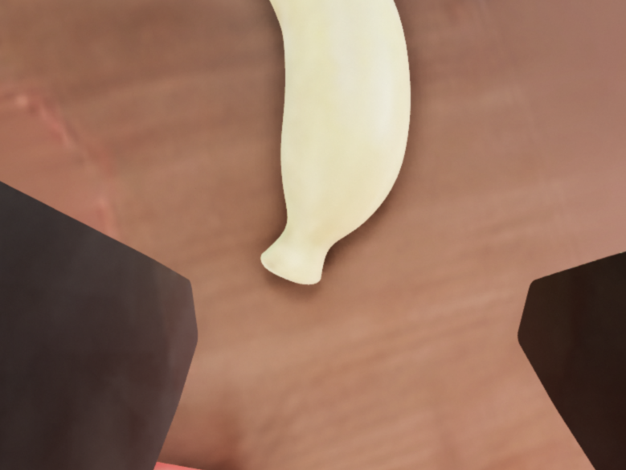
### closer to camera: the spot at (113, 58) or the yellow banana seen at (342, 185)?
The yellow banana seen at (342, 185).

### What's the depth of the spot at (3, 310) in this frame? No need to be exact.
Around 3cm.

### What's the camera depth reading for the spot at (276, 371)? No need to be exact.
Around 14cm.

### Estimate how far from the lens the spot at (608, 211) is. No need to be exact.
Around 14cm.

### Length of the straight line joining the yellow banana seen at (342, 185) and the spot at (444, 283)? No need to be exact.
Around 5cm.

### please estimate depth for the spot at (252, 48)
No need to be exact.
Around 14cm.

